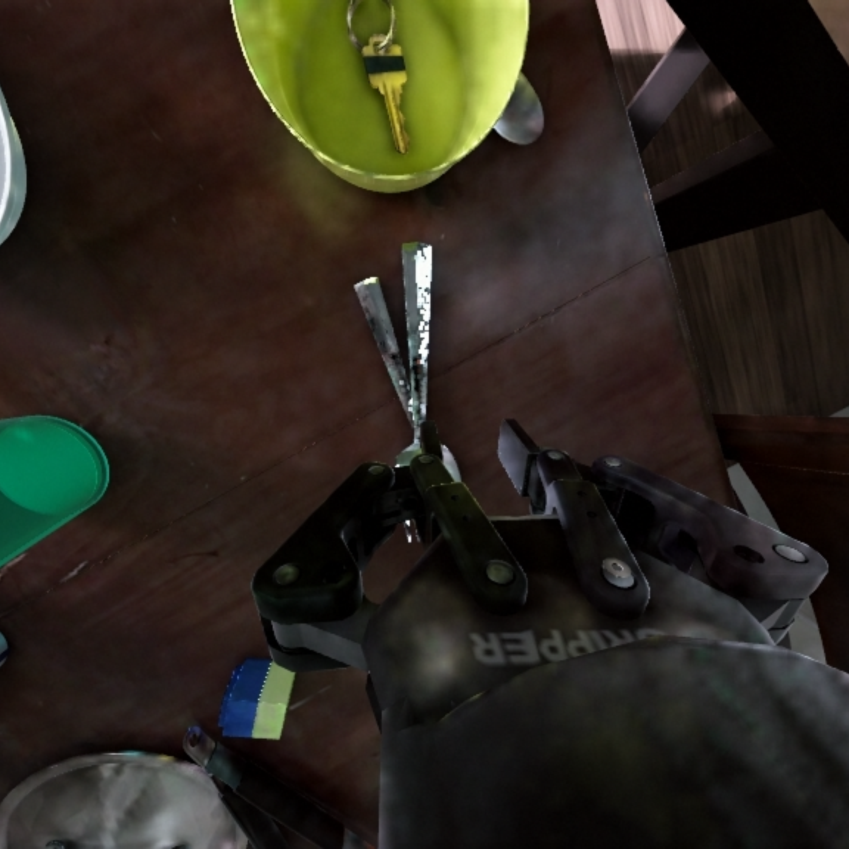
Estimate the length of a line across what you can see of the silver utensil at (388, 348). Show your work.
Physical size ≈ 9.3 cm
Opposite edges: (365, 280), (414, 426)
Size in the image = √((414 - 365)² + (426 - 280)²) = 154 px
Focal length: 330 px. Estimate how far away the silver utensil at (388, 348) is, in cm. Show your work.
Depth = focal length · physical size / size in the image = 330 · 9.3 / 154 = 19.9 cm
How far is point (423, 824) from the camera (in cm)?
3.7
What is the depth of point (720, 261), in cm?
99.4
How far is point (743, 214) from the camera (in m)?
0.346
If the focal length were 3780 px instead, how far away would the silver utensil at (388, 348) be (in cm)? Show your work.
Depth = focal length · physical size / size in the image = 3780 · 9.3 / 154 = 228.3 cm
